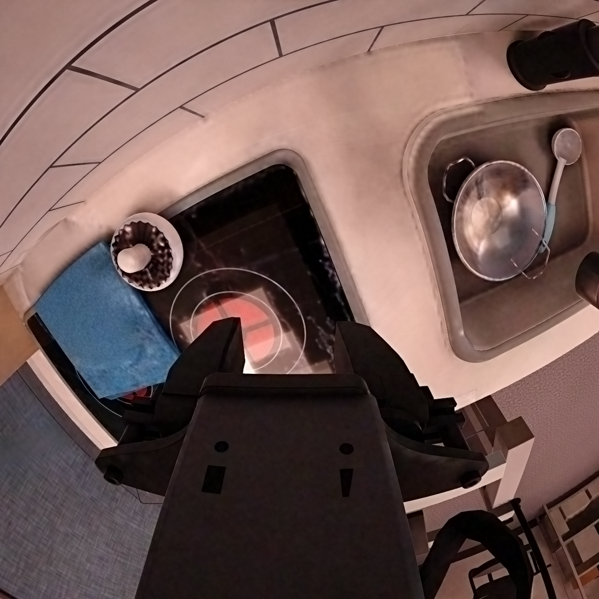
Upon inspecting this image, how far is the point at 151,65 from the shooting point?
6.4 centimetres

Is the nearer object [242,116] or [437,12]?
[437,12]

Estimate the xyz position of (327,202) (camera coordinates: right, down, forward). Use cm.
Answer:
(1.6, -5.4, 16.2)

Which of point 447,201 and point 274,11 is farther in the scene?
point 447,201

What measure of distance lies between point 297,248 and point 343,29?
117 millimetres

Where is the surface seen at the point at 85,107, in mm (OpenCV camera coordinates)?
(-67, -60, 64)

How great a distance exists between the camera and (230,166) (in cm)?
15.4

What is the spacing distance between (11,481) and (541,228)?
0.60 m

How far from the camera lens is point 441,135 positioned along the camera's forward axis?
13.9 cm

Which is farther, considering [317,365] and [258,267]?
[317,365]

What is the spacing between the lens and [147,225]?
0.14m

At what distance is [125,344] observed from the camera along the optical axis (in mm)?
190

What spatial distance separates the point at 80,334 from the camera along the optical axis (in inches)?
7.41

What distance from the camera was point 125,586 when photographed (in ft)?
0.76

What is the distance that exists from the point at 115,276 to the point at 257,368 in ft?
0.38

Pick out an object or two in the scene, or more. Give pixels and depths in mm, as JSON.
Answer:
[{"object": "silver metal pot", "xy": [506, 211], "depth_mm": 213}, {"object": "grey spoon", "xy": [566, 141], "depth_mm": 176}, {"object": "blue folded cloth", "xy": [115, 322], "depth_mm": 183}]

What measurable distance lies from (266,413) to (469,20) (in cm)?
19.6

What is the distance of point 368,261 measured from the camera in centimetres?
17.6
